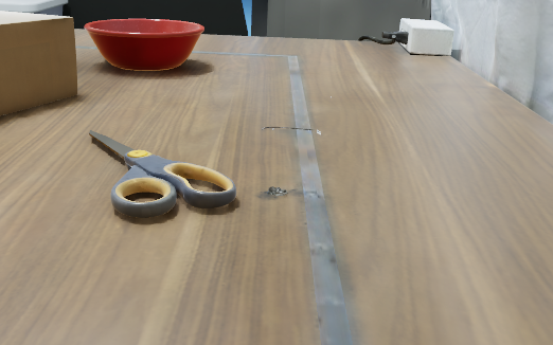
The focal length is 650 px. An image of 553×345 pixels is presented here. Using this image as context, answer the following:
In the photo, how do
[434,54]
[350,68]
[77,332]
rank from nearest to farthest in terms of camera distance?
[77,332] → [350,68] → [434,54]

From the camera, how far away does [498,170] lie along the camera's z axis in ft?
1.74

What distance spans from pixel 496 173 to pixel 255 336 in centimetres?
30.7

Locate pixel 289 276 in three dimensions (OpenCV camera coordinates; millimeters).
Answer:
(7, 56, 348)

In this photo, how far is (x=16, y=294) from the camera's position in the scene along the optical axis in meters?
0.32

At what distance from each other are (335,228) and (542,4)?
1.695 feet

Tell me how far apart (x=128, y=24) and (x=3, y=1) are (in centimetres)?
124.2

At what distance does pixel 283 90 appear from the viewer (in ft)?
2.60

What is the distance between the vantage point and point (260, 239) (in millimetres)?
390

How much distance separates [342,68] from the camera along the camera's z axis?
953 millimetres

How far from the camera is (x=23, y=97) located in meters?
0.65

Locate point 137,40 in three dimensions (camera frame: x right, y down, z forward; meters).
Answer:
(-0.177, -0.168, 0.827)

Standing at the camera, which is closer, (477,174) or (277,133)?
(477,174)

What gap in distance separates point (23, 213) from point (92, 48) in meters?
0.68

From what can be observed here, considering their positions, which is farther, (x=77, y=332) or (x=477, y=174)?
(x=477, y=174)

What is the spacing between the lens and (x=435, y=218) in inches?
16.96

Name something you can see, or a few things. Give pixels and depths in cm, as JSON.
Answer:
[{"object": "red bowl", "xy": [120, 48], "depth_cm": 83.9}, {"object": "white power strip box", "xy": [438, 38], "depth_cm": 108.6}, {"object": "grey scissors", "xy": [155, 176], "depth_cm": 45.9}]

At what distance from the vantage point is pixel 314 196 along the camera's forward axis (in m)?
0.46
